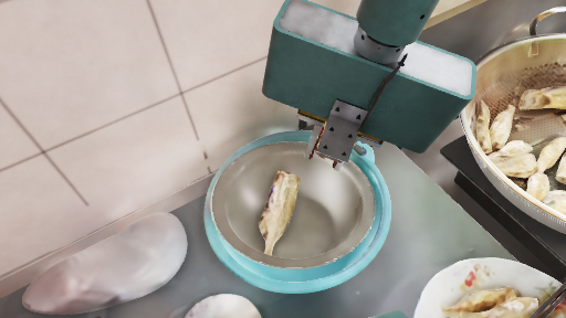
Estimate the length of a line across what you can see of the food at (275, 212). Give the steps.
Physical span ≈ 3.5 cm
Endpoints: (264, 208), (290, 217)
Span in the image = sqrt((290 - 264)^2 + (217 - 208)^2) = 28 px
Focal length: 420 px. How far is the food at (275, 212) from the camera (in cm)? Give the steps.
Distance = focal length * physical span / span in the image = 420 * 3.5 / 28 = 52.5 cm
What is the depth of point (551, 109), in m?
0.660
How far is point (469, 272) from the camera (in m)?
0.490
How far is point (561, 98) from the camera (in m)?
0.642
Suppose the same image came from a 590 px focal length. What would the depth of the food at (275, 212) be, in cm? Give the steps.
Distance = focal length * physical span / span in the image = 590 * 3.5 / 28 = 73.8 cm
